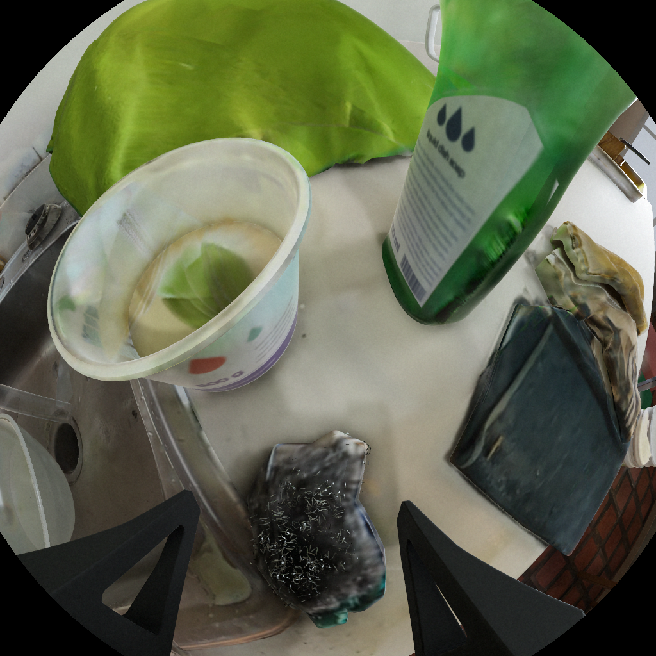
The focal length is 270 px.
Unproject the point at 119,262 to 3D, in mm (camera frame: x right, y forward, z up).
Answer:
(-113, 110, 36)

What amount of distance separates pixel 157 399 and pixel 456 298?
0.566 ft

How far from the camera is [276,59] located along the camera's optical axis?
0.427 ft

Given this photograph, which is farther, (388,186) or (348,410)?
(388,186)

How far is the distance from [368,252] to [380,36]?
249mm

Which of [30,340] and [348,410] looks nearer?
[348,410]

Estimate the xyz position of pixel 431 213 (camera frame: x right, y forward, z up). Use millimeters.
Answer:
(44, 101, 49)

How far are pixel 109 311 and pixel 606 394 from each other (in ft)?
1.046

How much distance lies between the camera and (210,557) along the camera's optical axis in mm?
101

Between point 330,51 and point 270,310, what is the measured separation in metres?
0.228

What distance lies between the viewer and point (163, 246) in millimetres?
135

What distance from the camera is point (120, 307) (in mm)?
113

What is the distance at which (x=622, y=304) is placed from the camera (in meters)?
0.151

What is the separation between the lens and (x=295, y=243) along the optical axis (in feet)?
0.228

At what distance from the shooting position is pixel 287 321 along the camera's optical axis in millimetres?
117

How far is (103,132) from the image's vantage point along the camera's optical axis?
9.6 centimetres

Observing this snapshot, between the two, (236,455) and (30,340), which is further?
(30,340)
